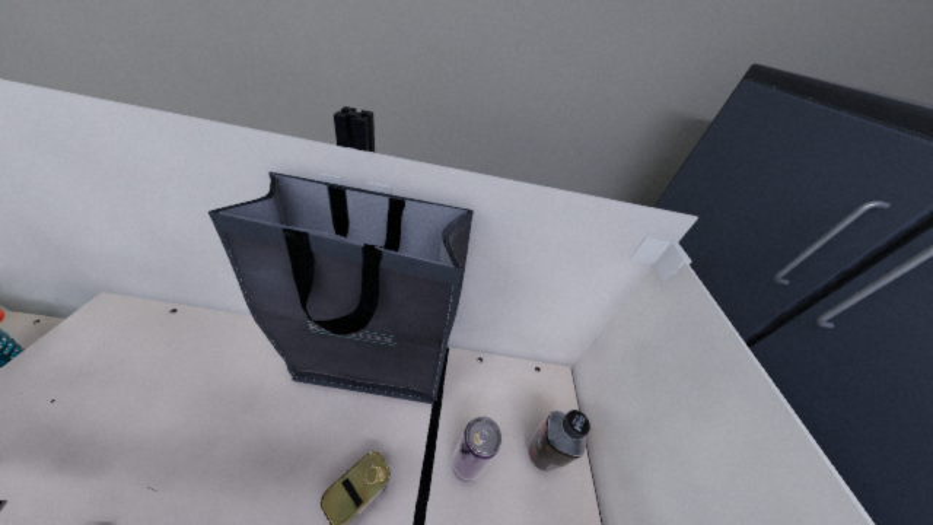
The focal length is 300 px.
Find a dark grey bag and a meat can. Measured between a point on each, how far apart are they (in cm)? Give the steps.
Dark grey bag: pixel (385, 328), depth ≈ 44.9 cm
Meat can: pixel (362, 495), depth ≈ 45.0 cm
Difference in the image plane ≈ 25.4 cm
Depth difference = 45.0 - 44.9 = 0.1 cm
Straight-line distance = √(difference in the image plane² + depth difference²) = √(25.4² + 0.1²) = 25.4 cm
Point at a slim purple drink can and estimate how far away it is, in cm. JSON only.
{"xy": [474, 438], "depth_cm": 43.8}
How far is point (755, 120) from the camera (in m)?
0.68
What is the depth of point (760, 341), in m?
0.59
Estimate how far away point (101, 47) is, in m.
1.09
